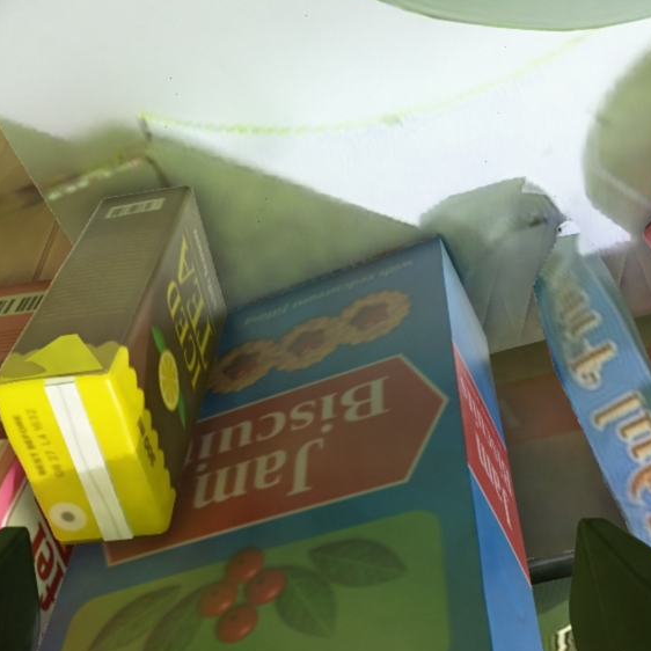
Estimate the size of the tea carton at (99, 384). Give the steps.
Physical size ≈ 13.3 cm
Endpoints: (56, 539), (153, 190)
Size in pixels = sqrt((153 - 56)^2 + (539 - 190)^2) = 362 px
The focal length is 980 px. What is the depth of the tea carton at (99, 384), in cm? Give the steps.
Depth = focal length * physical size / size in pixels = 980 * 13.3 / 362 = 36.0 cm
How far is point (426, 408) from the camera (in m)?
0.300
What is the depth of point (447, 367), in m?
0.312
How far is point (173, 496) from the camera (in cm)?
31.4
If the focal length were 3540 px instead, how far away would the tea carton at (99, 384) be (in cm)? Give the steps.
Depth = focal length * physical size / size in pixels = 3540 * 13.3 / 362 = 130.1 cm
